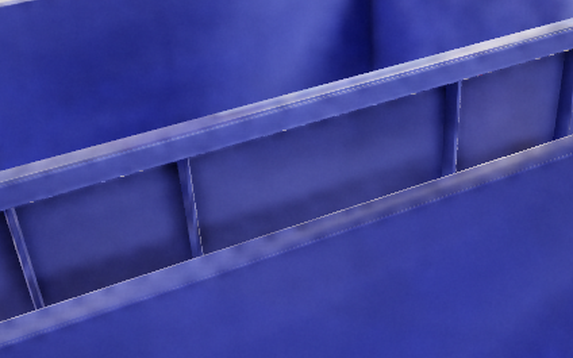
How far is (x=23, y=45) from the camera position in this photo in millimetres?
692

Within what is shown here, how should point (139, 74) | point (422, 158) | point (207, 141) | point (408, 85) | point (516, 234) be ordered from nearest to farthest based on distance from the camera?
point (516, 234), point (207, 141), point (408, 85), point (422, 158), point (139, 74)

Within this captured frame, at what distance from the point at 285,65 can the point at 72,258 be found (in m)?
0.434

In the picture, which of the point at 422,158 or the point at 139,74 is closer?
the point at 422,158

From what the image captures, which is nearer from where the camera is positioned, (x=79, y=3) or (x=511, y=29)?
(x=511, y=29)

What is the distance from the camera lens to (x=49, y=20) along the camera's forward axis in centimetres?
69.3

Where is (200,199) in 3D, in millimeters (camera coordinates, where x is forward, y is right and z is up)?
(460, -53, -13)

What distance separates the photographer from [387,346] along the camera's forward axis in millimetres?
369

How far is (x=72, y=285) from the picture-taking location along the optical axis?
0.451 meters

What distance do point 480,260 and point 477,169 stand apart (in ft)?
0.150

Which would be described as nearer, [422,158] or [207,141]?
[207,141]

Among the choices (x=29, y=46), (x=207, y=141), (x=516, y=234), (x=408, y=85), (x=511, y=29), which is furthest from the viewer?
(x=29, y=46)

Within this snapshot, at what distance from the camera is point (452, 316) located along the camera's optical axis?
0.380 m

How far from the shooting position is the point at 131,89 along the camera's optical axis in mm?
756

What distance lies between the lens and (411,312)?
36.6cm

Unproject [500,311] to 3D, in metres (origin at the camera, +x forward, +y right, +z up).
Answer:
(0.394, 0.112, -0.069)

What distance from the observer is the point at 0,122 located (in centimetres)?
71.4

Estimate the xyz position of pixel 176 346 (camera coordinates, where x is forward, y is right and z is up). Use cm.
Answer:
(31.4, -4.7, -7.1)

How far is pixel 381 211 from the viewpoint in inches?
13.25

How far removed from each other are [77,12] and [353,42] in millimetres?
310

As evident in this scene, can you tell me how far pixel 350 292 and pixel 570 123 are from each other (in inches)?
12.23

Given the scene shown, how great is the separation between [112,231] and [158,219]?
0.094ft

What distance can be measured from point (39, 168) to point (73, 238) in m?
0.056
